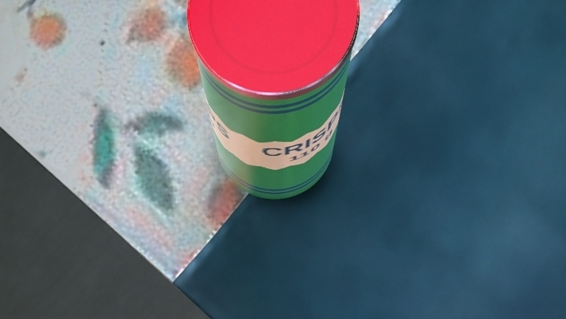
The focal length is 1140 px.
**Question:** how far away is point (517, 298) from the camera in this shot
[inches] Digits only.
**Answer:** 24.3

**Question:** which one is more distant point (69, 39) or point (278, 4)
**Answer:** point (69, 39)

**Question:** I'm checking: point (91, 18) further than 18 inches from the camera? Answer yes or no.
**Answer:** yes

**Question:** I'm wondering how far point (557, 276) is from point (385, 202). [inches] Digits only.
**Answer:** 4.0

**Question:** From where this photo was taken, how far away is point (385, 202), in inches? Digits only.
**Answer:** 24.9

